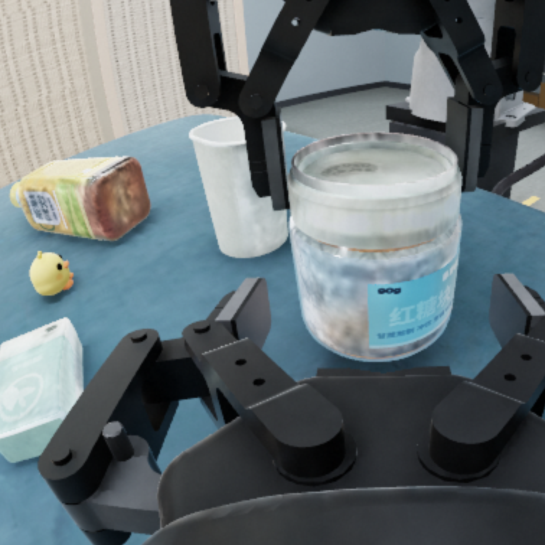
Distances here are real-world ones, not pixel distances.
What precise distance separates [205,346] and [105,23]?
3.896 feet

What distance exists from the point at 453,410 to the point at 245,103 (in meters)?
0.115

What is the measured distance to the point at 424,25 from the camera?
0.114 metres

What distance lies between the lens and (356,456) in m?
0.064

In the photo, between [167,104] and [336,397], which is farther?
[167,104]

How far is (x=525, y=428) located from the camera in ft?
0.198

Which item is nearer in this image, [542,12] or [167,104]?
[542,12]

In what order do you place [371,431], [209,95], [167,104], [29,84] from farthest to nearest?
[167,104] > [29,84] > [209,95] > [371,431]

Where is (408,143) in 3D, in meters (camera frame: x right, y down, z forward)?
(0.059, -0.059, 0.168)

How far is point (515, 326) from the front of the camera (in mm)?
108

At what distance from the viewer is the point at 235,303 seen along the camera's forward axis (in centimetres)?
13.1

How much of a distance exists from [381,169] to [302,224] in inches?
1.56

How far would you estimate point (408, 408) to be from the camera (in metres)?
0.073

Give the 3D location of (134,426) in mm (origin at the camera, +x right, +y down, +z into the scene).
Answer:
(-35, 36, 91)

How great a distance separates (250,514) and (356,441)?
0.042 meters

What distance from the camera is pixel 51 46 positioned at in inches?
34.13

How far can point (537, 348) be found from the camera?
7.3 cm
